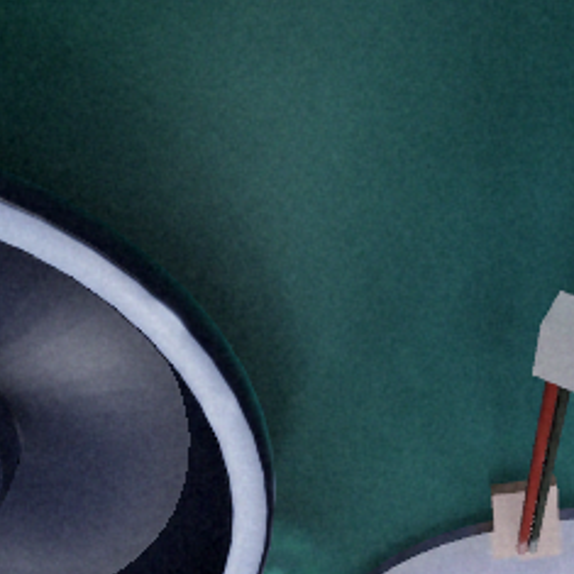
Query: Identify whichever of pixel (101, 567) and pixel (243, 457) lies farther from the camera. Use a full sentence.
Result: Of pixel (101, 567) and pixel (243, 457), the more remote from the camera is pixel (101, 567).
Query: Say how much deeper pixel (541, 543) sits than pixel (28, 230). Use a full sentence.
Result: Along the optical axis, pixel (541, 543) is offset behind pixel (28, 230) by 29 millimetres.
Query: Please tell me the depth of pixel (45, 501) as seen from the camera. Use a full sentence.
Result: Measured from the camera, pixel (45, 501) is 115 millimetres away.
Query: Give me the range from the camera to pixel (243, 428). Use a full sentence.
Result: Pixel (243, 428) appears at a camera distance of 96 millimetres.
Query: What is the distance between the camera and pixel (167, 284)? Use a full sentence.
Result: The depth of pixel (167, 284) is 91 millimetres.
